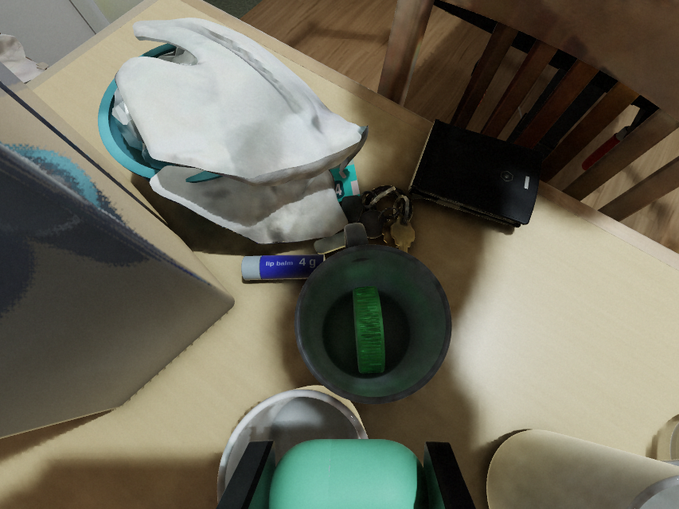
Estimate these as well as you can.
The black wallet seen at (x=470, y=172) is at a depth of 0.275 metres.
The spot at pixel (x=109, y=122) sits 0.232 metres from the camera.
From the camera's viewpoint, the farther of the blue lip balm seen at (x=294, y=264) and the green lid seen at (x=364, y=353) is the blue lip balm.
